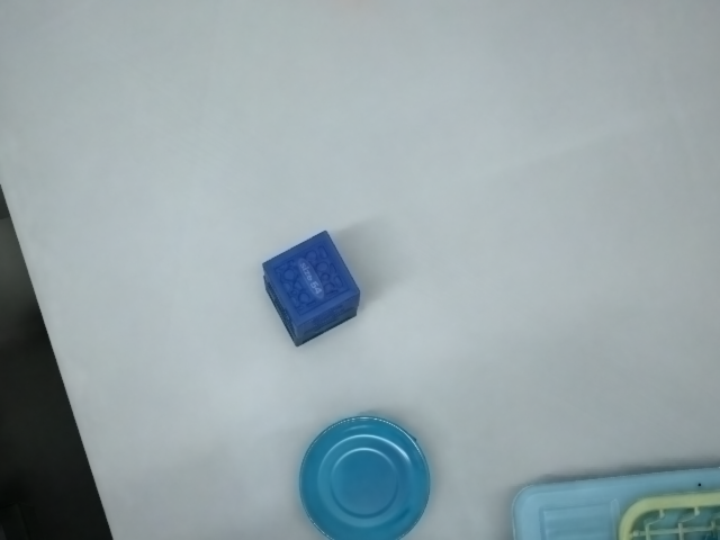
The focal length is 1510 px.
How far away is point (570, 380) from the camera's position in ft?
3.910

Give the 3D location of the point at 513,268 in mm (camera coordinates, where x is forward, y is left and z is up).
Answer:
(1209, -123, 1)

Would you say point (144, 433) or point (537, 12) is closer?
point (144, 433)

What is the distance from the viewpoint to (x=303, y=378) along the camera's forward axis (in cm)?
118.8

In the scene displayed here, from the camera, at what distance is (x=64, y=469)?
1902 mm

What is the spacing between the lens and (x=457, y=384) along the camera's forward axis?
1189mm

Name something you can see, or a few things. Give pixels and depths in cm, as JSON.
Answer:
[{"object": "blue block", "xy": [316, 286], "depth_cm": 109.3}, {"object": "blue round dish", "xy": [365, 492], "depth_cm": 112.6}, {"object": "light green dish rack", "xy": [687, 502], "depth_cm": 106.8}]

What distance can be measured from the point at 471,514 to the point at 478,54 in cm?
37.5

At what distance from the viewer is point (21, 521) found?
1699mm

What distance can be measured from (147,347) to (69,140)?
0.599 feet

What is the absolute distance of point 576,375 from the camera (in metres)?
1.193

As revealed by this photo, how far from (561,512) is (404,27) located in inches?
16.76

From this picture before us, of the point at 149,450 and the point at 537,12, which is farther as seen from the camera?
the point at 537,12

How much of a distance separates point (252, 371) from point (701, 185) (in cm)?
39.4

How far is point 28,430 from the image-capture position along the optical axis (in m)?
1.911

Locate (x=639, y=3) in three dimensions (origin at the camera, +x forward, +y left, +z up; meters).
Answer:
(1.256, -0.233, 0.222)

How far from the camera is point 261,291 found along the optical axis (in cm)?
120.1
